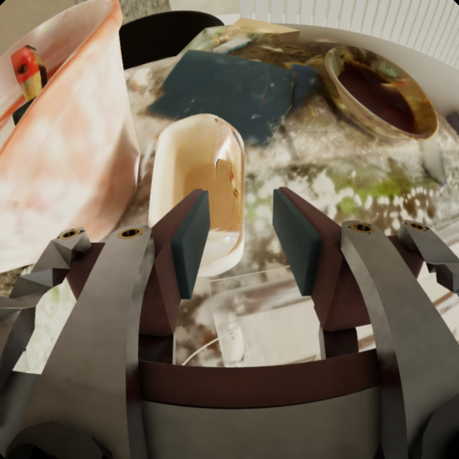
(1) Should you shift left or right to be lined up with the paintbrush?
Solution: left
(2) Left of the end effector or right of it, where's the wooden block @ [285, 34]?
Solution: right
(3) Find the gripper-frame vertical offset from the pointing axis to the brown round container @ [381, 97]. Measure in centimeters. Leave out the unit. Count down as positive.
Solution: -11.9
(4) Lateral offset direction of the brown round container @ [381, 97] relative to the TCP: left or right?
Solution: right
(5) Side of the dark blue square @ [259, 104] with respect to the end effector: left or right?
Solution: right
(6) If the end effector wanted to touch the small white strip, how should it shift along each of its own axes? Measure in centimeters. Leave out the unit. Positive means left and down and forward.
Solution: [-0.5, -19.6, 23.4]
